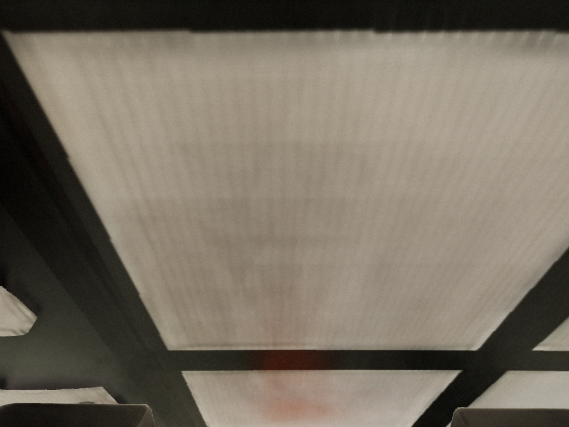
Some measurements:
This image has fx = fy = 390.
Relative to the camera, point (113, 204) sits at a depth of 6.6 cm.
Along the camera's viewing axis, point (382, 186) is 6.2 cm out.
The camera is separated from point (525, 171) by 5.9 cm.
